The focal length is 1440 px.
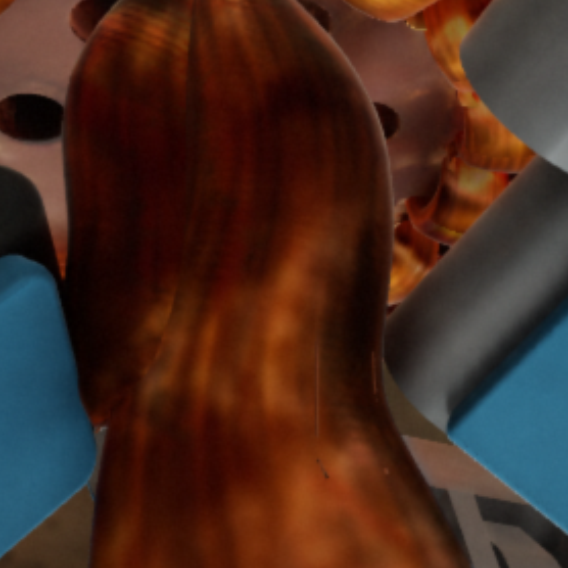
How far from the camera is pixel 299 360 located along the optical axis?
0.108 metres

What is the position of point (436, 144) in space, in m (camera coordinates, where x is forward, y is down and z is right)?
(0.203, -0.020, 0.022)

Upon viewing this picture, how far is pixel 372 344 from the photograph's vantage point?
0.111 m

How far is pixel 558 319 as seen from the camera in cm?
10.3

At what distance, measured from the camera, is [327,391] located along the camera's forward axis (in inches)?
4.23

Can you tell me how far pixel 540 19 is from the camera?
8.2cm

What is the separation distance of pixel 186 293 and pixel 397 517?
0.077 ft

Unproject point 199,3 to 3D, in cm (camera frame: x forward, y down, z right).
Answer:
(12.5, -2.5, -0.7)

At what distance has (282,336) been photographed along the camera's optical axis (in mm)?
109

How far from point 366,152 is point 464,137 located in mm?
81

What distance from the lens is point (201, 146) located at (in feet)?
0.380

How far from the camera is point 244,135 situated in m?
0.114

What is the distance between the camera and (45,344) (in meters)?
0.107

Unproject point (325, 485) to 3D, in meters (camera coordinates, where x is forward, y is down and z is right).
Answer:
(0.104, 0.014, 0.003)
